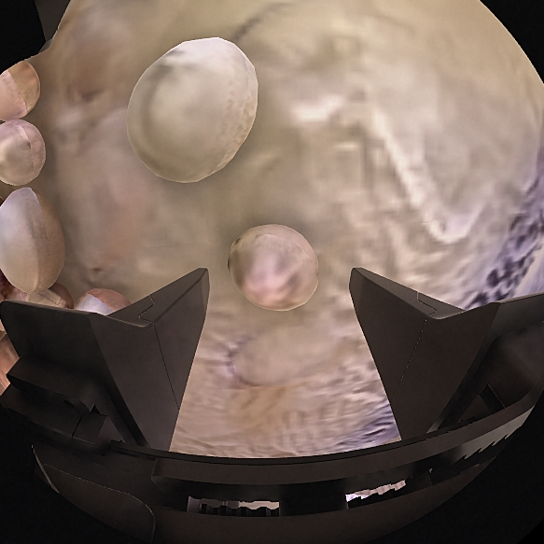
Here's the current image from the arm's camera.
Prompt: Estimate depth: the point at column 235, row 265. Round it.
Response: 11 centimeters

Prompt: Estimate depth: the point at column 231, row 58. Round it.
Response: 7 centimeters

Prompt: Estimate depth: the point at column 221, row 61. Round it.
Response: 6 centimeters

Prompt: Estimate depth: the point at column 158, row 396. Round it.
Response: 6 centimeters

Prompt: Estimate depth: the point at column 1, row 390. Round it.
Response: 15 centimeters

